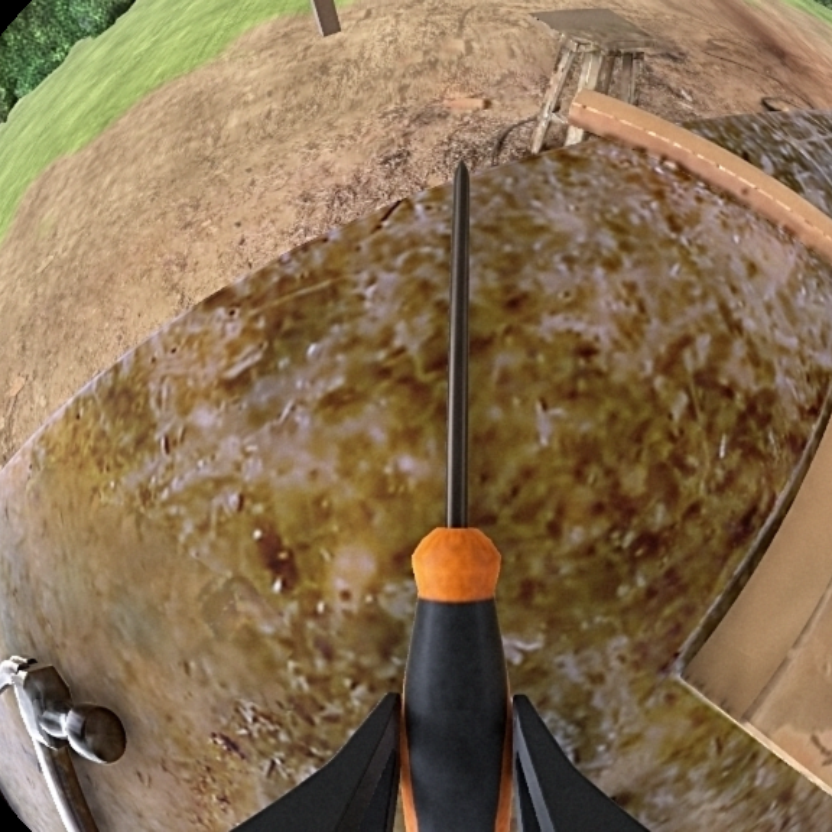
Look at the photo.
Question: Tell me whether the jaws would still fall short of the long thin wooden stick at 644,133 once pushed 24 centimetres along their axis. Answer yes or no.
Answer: No.

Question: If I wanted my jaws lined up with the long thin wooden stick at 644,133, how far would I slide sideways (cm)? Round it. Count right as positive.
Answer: 8

